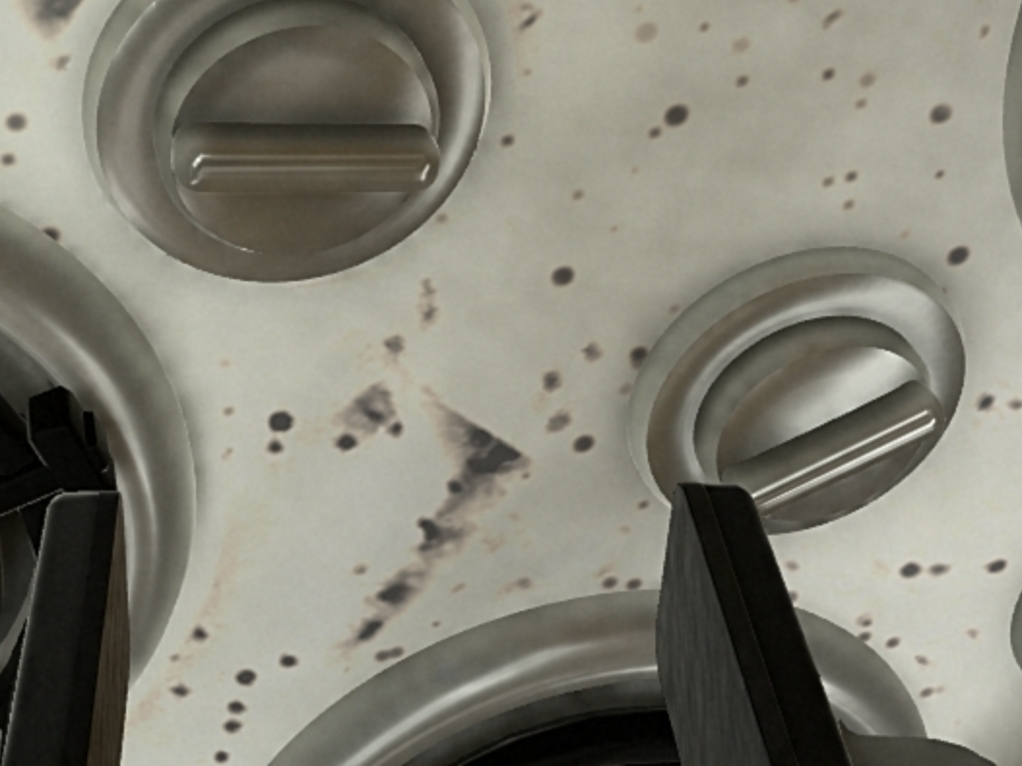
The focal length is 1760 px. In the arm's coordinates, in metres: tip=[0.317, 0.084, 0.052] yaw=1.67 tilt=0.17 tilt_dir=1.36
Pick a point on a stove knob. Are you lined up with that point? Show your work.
Stove knob: pixel (336, 107)
Where the gripper would land: (282, 191)
Offset right in the picture: about 0.007 m
Offset up in the picture: about 0.007 m
Picture right, in the arm's axes = (cos(yaw), sin(yaw)) = (cos(1.67), sin(1.67)) = (-0.099, 0.995)
Picture up, in the arm's axes = (-sin(yaw), cos(yaw)) = (-0.995, -0.099)
Move = offset right * picture right + offset up * picture up = 0.007 * (-0.099, 0.995) + 0.007 * (-0.995, -0.099) = (-0.008, 0.006) m
Target = tip + move = (0.317, 0.084) + (-0.008, 0.006) = (0.309, 0.090) m
Length of the move = sqrt((-0.008)^2 + 0.006^2) = 0.010 m
Lined up (within 0.02 m)? 0.010 < 0.02, so yes
